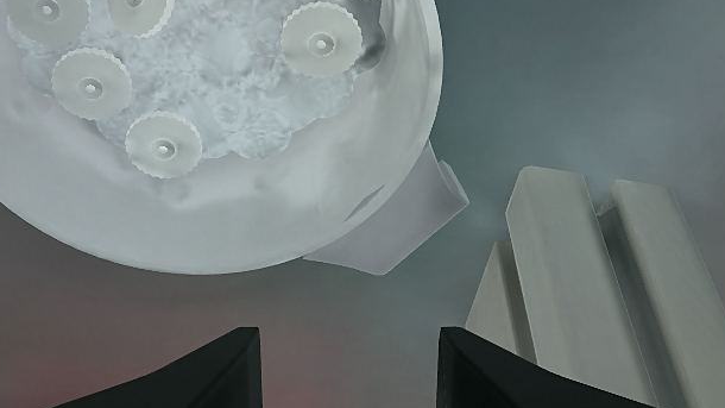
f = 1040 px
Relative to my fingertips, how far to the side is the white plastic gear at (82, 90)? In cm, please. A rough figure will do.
Around 5 cm to the left.
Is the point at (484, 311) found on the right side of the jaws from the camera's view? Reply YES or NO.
YES
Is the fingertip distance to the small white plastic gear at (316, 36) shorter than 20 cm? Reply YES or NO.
YES
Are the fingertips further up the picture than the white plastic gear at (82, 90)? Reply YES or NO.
NO.
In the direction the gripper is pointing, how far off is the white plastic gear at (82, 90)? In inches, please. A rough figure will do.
Around 3 in to go.
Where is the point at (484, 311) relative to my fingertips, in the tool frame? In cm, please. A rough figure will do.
It's 4 cm to the right, 6 cm down and 13 cm forward.
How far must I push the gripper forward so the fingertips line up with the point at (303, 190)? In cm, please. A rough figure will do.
9 cm forward.
